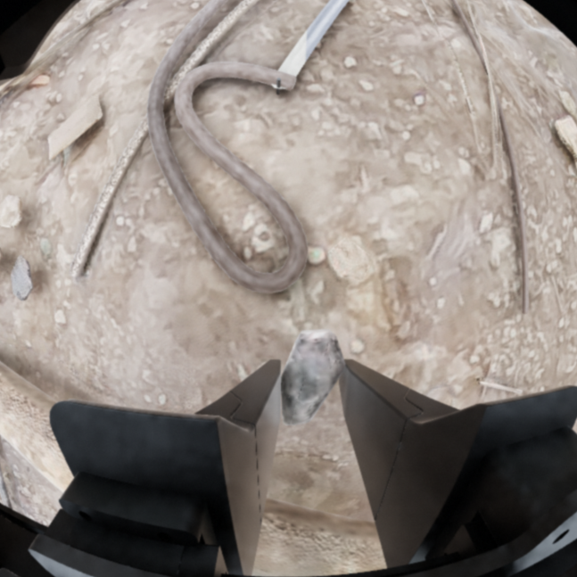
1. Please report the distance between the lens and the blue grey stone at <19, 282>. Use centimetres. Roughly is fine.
16cm.
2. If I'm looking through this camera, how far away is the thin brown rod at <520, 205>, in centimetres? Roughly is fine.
16cm.
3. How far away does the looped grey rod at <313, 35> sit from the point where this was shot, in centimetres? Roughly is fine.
16cm.
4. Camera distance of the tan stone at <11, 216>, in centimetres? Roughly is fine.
16cm.
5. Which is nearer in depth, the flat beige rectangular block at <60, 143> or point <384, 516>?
Point <384, 516>.
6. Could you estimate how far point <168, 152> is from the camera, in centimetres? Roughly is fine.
15cm.
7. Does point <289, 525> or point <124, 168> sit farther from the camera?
Point <124, 168>.
